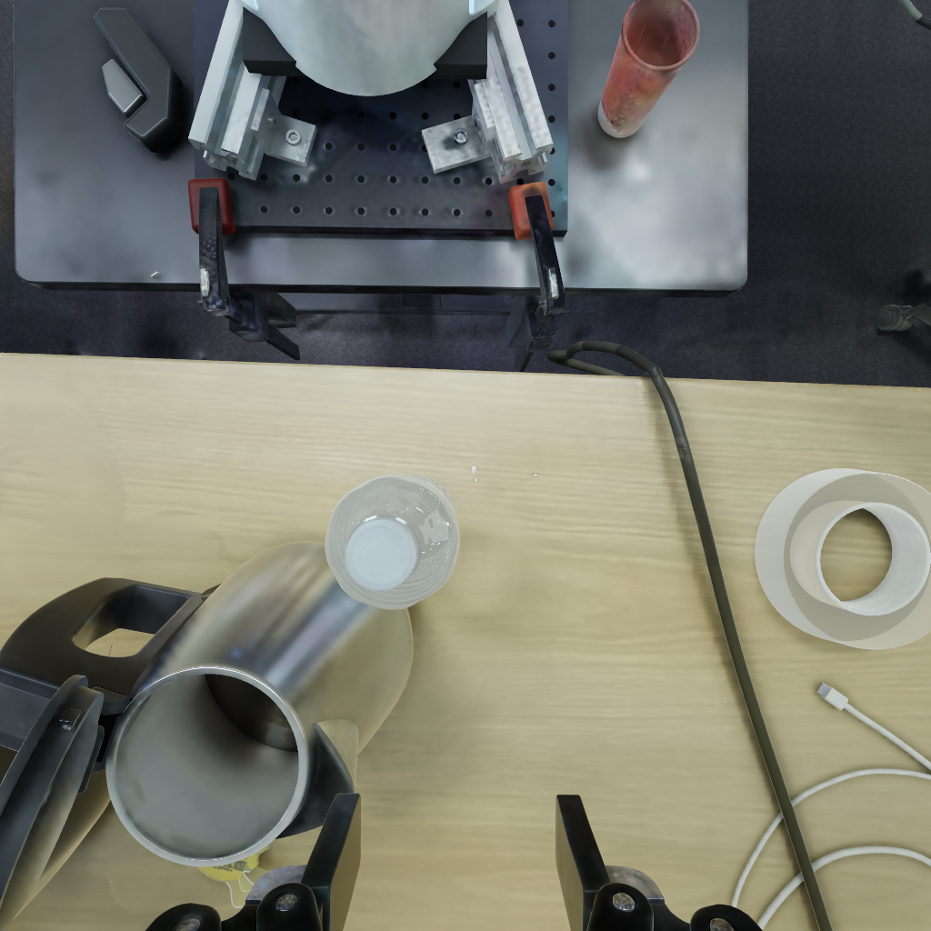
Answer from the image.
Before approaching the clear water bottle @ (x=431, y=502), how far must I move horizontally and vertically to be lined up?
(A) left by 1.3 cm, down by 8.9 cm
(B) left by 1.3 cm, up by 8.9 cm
B
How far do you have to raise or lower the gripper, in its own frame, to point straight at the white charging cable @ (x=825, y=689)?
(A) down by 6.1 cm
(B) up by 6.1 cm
A
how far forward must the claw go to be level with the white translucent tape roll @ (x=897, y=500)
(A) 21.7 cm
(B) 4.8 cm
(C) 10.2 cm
A
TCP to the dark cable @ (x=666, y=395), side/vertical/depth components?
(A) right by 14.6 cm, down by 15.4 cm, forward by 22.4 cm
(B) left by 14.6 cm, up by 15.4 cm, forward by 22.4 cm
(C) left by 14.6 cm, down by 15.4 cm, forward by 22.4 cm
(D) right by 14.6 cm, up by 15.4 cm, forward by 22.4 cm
D
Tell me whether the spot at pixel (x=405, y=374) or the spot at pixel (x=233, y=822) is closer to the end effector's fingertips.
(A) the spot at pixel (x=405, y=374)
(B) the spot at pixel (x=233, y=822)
B
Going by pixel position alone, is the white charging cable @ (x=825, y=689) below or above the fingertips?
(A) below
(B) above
B
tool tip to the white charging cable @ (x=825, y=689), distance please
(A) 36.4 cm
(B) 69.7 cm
A
